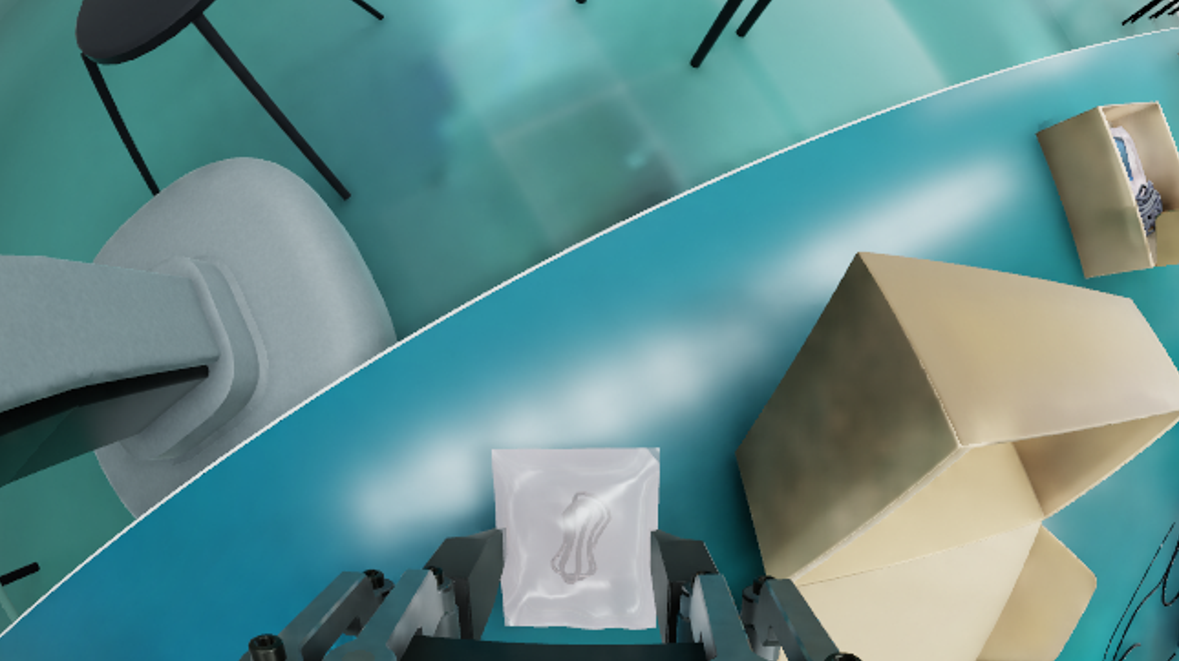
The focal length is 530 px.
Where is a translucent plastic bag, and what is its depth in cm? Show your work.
Position in the image: (602, 504)
Endpoints: (502, 538), (650, 538)
Span in the image = 650 - 502 = 148 px
Physical span ≈ 4.5 cm
Distance from the camera = focal length × physical span / span in the image = 530 × 4.5 / 148 = 16.1 cm
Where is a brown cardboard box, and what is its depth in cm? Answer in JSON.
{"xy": [892, 521], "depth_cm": 18.4}
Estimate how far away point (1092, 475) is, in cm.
16.3
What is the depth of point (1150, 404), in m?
0.10
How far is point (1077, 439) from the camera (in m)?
0.17
